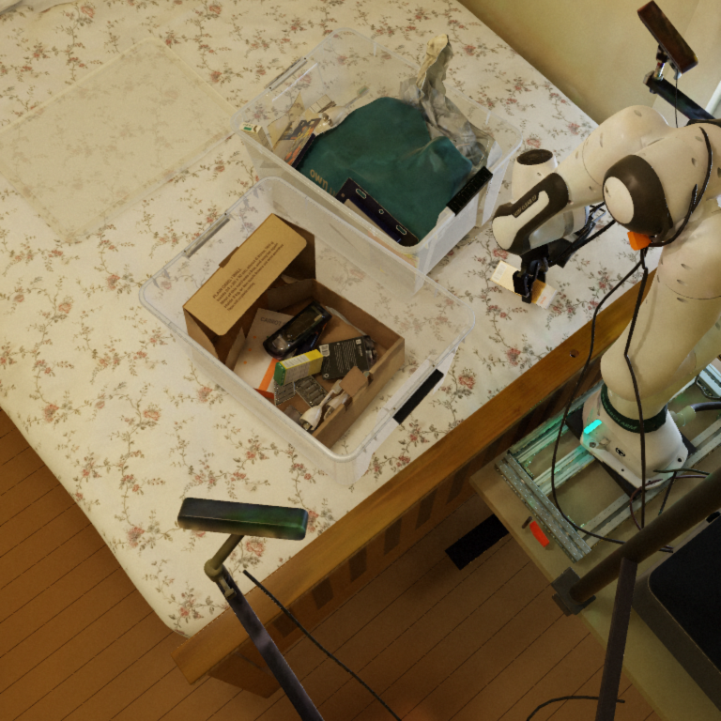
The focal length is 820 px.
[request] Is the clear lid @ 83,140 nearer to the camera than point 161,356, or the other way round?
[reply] That's point 161,356.
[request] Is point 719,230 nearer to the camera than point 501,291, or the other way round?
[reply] That's point 719,230.
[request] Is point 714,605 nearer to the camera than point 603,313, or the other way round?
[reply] That's point 714,605.
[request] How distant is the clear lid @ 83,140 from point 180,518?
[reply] Roughly 129 centimeters in a straight line.
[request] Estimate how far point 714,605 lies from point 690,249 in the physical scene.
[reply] Best guess: 64 centimeters.
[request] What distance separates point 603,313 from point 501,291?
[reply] I get 24 centimeters.
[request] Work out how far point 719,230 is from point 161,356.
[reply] Roughly 114 centimeters in a straight line.
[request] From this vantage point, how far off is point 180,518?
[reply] 109 centimeters, roughly.
